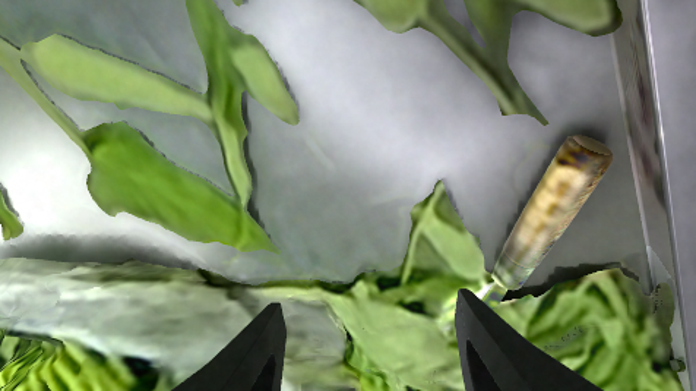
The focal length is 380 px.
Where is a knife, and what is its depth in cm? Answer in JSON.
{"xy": [516, 264], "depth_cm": 23.7}
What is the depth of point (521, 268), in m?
0.24
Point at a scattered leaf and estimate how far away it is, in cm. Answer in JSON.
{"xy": [133, 172], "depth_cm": 26.3}
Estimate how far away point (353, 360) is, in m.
0.33
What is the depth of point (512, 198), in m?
0.24
